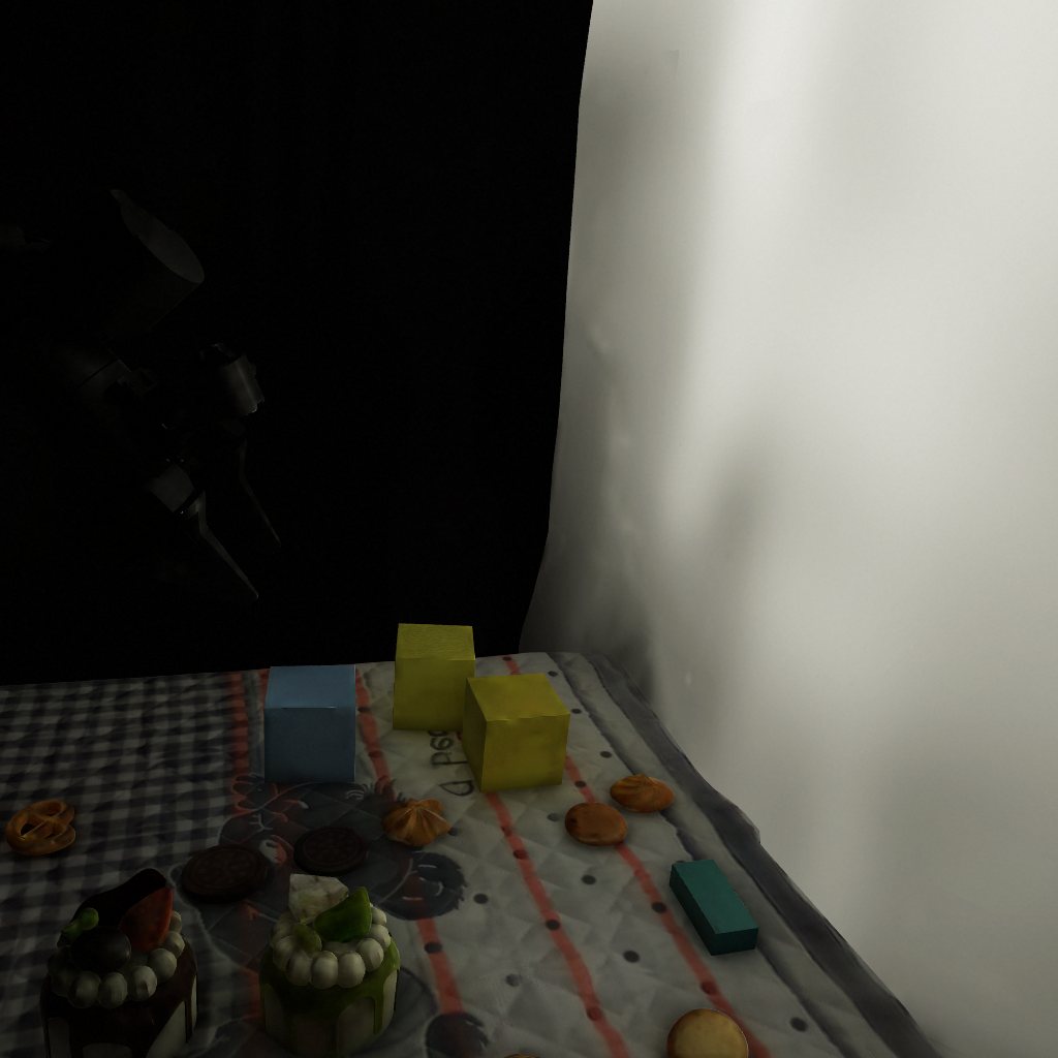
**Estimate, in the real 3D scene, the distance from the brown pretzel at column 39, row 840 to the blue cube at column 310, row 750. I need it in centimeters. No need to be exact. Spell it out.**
Seventeen centimetres

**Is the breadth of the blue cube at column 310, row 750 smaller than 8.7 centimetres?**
Yes

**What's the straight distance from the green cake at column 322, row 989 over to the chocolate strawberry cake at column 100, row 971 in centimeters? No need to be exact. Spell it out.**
Ten centimetres

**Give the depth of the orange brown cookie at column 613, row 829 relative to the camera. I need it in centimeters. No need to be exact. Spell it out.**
Sixty-three centimetres

